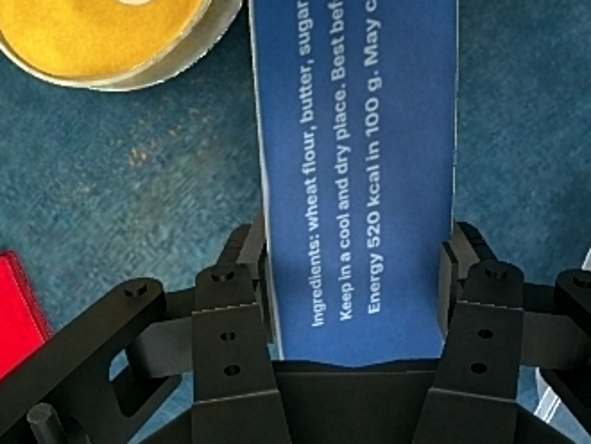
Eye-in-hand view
Seen from the camera, the surface at (x=124, y=47) lies at a depth of 22.1 cm.
In camera coordinates, the surface at (x=416, y=414) has a depth of 7.6 cm.
From the viewpoint of this photo, the surface at (x=414, y=178) is 12.2 cm away.
The distance separating the surface at (x=416, y=414) and the surface at (x=214, y=328) is roughly 3.6 cm.
